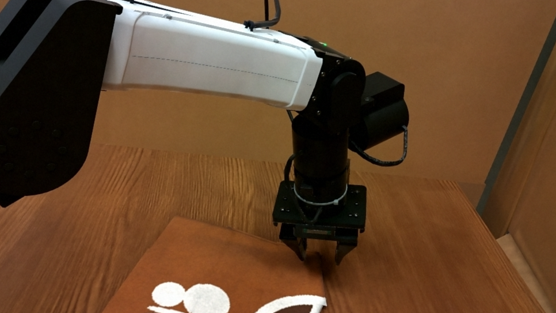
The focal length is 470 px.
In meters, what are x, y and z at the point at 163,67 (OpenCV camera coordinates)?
(-0.077, -0.059, 0.318)

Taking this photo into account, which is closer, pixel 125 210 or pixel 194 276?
pixel 194 276

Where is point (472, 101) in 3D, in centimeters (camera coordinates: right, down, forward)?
(32.4, -9.1, 78.7)

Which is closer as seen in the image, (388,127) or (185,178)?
(388,127)

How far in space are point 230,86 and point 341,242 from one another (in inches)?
9.68

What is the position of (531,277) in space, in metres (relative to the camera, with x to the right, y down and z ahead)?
(0.359, 0.171, 0.669)

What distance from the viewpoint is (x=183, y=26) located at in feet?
1.038

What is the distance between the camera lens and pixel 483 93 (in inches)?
30.73

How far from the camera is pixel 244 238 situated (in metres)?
0.616

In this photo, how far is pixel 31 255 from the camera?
0.557m

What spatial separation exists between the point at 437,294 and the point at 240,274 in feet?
0.821

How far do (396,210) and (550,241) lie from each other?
215mm

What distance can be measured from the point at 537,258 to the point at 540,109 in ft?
0.723

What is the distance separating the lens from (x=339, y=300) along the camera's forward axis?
56.5cm

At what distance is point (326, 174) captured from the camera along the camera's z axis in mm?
478

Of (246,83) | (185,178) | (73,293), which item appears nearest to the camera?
(246,83)

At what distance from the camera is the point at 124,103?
76.3cm

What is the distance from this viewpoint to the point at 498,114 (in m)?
0.801

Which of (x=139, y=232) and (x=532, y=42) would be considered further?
(x=532, y=42)

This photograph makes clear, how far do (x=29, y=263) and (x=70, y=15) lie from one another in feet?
1.287

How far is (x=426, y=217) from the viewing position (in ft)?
2.452

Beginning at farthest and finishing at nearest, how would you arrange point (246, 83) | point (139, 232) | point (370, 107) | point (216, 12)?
point (216, 12) > point (139, 232) > point (370, 107) > point (246, 83)

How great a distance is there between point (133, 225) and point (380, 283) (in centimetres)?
32.9
